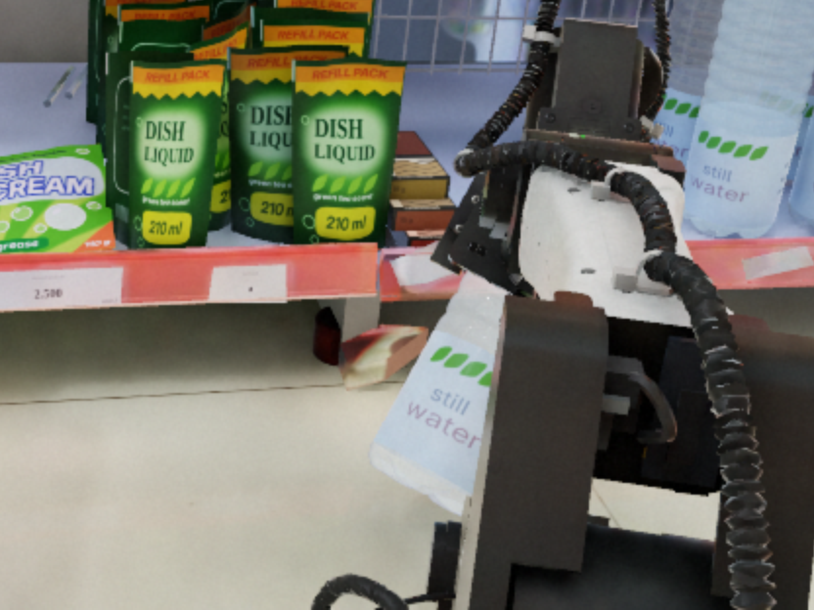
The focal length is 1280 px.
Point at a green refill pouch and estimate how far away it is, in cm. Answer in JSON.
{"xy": [175, 118], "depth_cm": 88.2}
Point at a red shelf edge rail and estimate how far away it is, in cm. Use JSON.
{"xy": [159, 268], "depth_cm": 90.8}
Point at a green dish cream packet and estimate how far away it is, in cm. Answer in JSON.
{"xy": [61, 200], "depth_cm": 93.3}
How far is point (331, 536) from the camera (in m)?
0.83
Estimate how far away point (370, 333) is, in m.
1.00
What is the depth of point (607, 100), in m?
0.62
